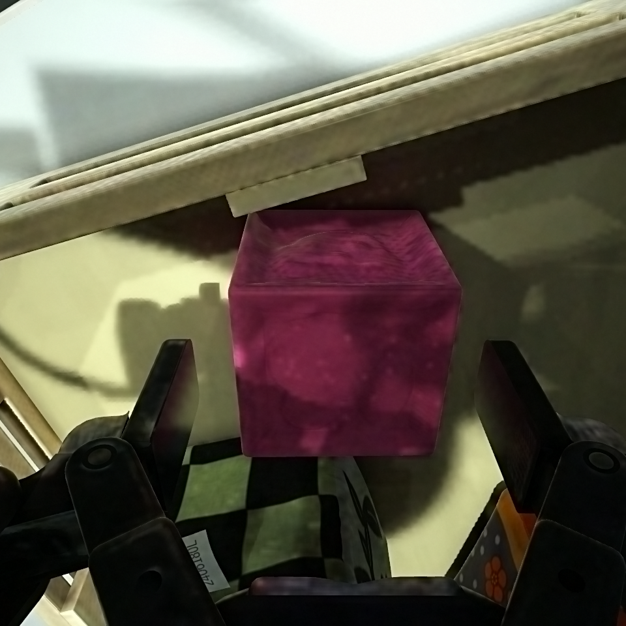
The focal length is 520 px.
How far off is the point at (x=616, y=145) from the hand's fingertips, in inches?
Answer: About 4.1 inches from the point at (x=616, y=145).
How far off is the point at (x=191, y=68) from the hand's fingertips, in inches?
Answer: About 3.5 inches from the point at (x=191, y=68).
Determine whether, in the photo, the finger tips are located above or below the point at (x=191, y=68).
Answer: The finger tips appear below the point at (x=191, y=68) in the photo.
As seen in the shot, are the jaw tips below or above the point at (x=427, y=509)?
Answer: The jaw tips appear above the point at (x=427, y=509) in the shot.
